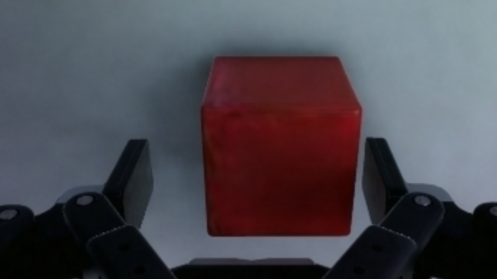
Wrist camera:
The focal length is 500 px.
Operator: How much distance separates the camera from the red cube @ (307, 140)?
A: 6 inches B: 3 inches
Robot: A: 6 inches
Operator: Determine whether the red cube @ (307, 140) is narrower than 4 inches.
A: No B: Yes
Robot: B: Yes
